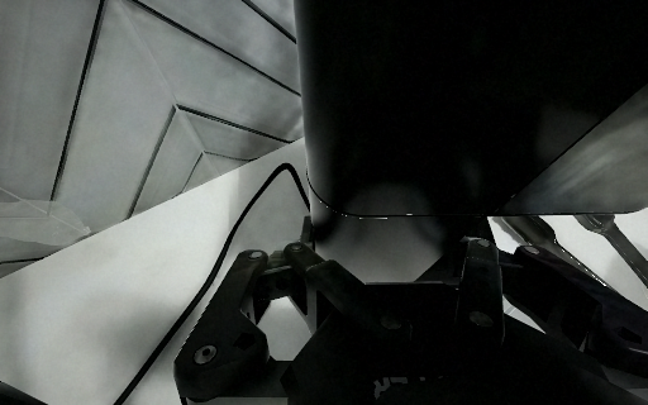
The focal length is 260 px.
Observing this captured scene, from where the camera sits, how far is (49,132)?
19.4cm

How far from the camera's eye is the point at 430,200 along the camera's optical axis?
0.093 meters

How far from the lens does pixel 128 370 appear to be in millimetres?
216

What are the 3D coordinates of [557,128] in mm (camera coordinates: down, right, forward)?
(-19, 59, 64)

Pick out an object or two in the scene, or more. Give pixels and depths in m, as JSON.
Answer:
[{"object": "black power cord", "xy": [170, 336], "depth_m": 0.216}]

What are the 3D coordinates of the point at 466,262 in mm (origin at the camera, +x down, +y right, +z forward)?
(23, 55, 98)

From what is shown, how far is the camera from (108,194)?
257mm

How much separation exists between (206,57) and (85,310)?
25.9 cm

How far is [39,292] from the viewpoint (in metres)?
0.249

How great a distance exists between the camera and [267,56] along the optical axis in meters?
0.248

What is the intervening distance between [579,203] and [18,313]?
1.380 ft

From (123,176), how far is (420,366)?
11.77 inches

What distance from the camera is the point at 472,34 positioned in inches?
1.78

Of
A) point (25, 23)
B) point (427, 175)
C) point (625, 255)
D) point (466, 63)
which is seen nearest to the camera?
point (466, 63)

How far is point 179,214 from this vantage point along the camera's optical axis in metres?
0.295

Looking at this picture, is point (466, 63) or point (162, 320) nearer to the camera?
point (466, 63)

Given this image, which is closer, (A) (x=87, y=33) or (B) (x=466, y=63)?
(B) (x=466, y=63)

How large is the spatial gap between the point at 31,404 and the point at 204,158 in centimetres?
29.3
